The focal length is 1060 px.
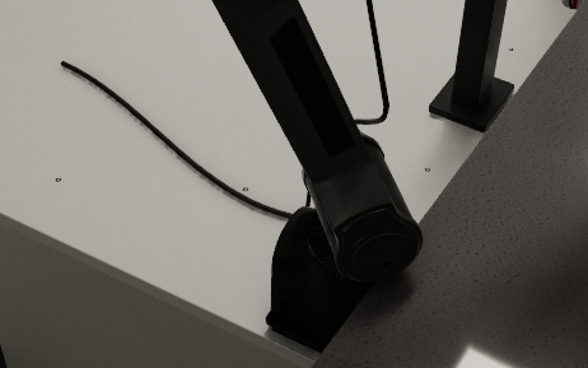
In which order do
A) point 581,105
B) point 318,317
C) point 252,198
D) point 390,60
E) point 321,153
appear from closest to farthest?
point 321,153 → point 318,317 → point 581,105 → point 252,198 → point 390,60

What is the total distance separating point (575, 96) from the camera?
0.893 meters

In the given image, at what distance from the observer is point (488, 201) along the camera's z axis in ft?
2.635

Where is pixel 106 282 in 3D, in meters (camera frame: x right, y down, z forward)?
(-0.209, 0.109, 1.198)

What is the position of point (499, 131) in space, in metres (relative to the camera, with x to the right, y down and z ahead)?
(0.168, -0.042, 0.860)

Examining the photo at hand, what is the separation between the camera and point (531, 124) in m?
0.867

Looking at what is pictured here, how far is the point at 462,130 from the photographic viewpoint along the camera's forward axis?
1.011 m

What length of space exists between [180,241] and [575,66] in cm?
37.6

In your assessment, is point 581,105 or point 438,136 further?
point 438,136

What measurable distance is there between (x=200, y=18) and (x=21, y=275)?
0.399 m

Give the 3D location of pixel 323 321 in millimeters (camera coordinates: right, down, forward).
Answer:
(22, 103, 798)

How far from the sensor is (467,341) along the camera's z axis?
2.331ft

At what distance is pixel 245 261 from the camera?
2.927 ft

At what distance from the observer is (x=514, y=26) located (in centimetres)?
113.1

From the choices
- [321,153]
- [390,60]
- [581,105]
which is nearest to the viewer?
[321,153]

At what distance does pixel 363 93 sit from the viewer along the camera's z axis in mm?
1048

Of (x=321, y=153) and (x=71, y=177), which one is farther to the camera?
(x=71, y=177)

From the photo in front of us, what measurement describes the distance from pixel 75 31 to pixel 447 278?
1.789 ft

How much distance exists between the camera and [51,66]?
1.072 meters

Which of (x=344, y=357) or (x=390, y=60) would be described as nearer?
(x=344, y=357)

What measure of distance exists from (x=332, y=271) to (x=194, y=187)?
23.7cm

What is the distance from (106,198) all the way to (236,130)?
14.2 centimetres

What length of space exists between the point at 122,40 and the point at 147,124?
0.142 metres
